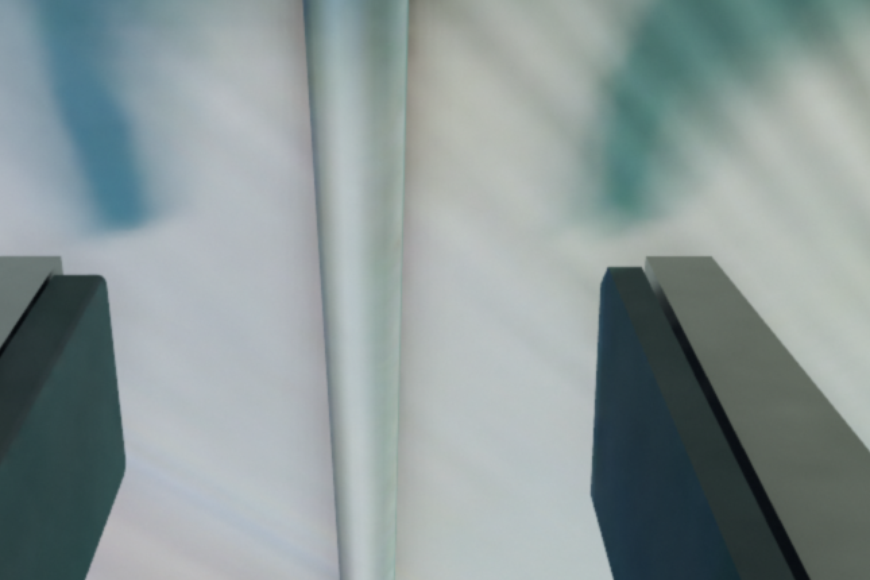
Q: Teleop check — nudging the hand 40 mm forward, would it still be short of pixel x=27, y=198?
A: No
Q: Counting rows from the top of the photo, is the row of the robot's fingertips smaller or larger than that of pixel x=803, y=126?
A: Larger
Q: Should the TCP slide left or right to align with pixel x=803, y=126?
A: Right
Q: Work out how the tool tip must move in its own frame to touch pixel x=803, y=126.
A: Right 32 mm, up 12 mm and forward 15 mm
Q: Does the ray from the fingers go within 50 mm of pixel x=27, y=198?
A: Yes
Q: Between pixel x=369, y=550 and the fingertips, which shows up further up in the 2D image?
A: The fingertips
